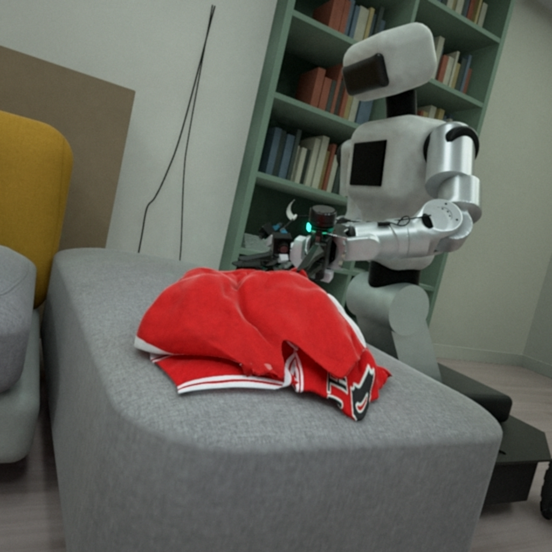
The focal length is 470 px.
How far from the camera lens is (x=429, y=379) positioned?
0.719 metres

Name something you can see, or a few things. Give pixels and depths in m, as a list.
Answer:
- red garment (236, 332): 0.528 m

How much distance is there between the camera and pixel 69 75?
1.457m

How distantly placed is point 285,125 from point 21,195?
1.481m

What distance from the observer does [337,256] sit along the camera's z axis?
2.651 ft

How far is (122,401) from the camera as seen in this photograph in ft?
1.518

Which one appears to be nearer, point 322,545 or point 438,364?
point 322,545

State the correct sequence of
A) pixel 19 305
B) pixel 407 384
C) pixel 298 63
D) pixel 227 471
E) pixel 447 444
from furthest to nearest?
pixel 298 63
pixel 19 305
pixel 407 384
pixel 447 444
pixel 227 471

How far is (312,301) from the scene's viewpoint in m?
0.611

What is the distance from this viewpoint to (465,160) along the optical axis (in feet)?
2.858

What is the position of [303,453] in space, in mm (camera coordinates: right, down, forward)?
(27, 174, 461)

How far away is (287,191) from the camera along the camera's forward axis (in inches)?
91.41

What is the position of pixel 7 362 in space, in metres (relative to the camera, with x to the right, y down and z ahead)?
(-0.401, 0.130, 0.704)

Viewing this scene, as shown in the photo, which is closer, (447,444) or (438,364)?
(447,444)

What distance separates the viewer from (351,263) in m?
2.271

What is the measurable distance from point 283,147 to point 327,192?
0.287 m

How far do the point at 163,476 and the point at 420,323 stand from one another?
82.0cm

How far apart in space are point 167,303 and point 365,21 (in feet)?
6.836
